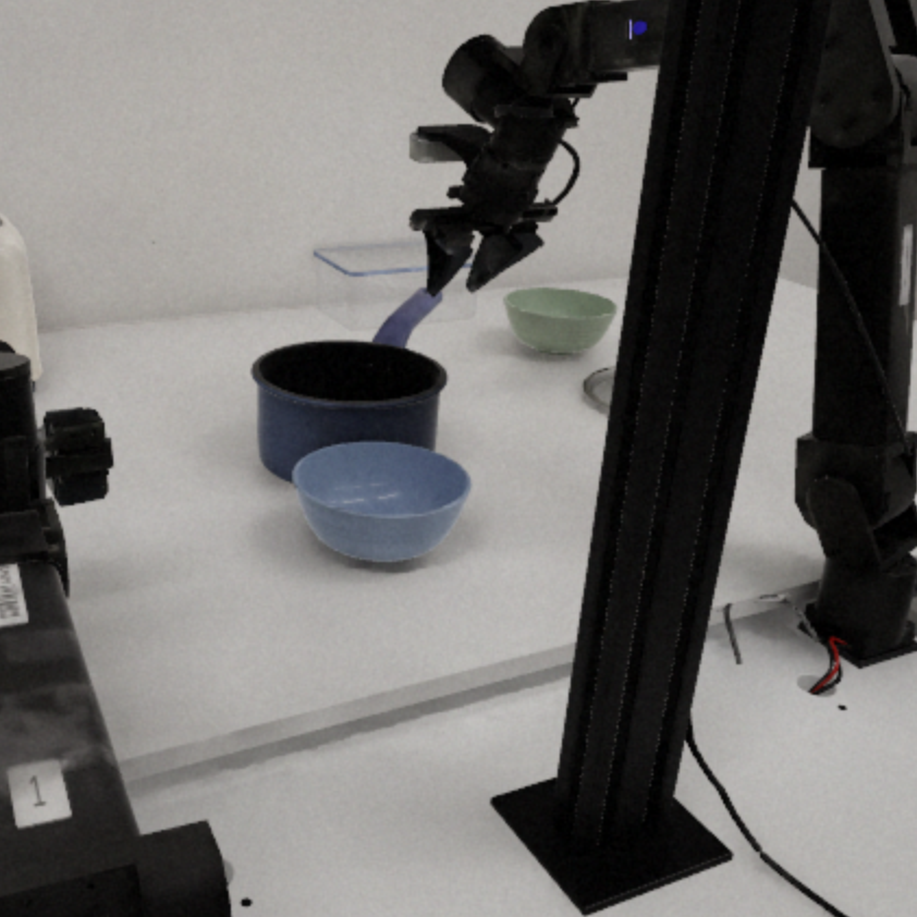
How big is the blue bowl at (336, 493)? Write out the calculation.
Real size ≈ 12.1 cm
Edge pixels: (298, 502), (465, 502)
Apparent size = 465 - 298 = 167 px
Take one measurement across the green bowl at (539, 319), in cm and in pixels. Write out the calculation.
Real size ≈ 11.9 cm
Edge pixels: (508, 321), (612, 321)
Apparent size = 612 - 508 = 104 px
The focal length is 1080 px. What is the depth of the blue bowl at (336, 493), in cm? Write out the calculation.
Distance = focal length * real size / apparent size = 1080 * 12.1 / 167 = 78.3 cm
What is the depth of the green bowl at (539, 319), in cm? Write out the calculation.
Distance = focal length * real size / apparent size = 1080 * 11.9 / 104 = 123.6 cm
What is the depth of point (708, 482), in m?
0.52
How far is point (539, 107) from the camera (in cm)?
84.6
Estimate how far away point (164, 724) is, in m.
0.62
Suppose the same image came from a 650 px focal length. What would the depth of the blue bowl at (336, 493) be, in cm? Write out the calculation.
Distance = focal length * real size / apparent size = 650 * 12.1 / 167 = 47.1 cm
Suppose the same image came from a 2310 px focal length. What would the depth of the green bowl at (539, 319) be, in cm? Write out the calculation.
Distance = focal length * real size / apparent size = 2310 * 11.9 / 104 = 264.3 cm
